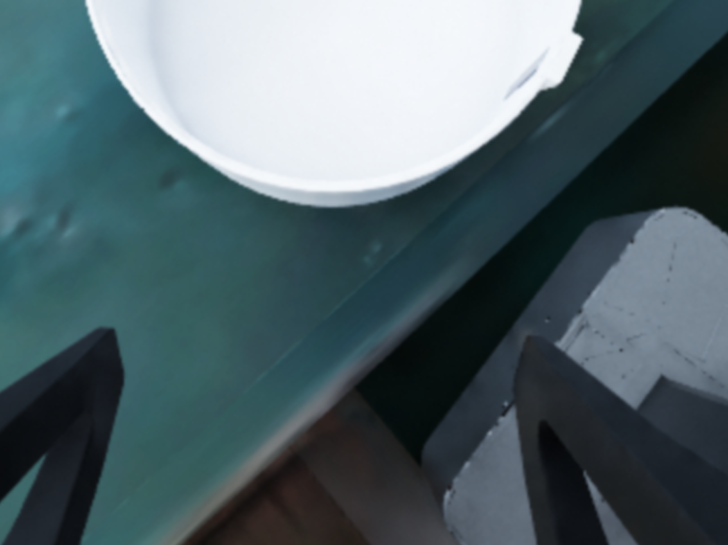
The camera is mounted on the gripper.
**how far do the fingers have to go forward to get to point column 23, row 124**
I'd say 172 mm.

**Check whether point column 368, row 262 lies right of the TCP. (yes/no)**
Yes

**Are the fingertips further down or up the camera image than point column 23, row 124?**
In the camera image, the fingertips appear further down.

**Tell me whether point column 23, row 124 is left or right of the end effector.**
I'd say left.

